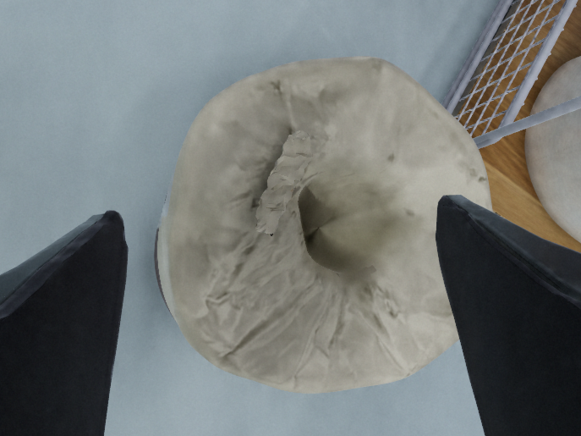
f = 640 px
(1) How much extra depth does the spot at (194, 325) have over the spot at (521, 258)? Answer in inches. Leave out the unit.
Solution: 3.6
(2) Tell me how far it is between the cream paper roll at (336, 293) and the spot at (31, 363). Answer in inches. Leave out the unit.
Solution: 4.7
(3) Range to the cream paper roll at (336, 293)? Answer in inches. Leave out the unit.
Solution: 8.1
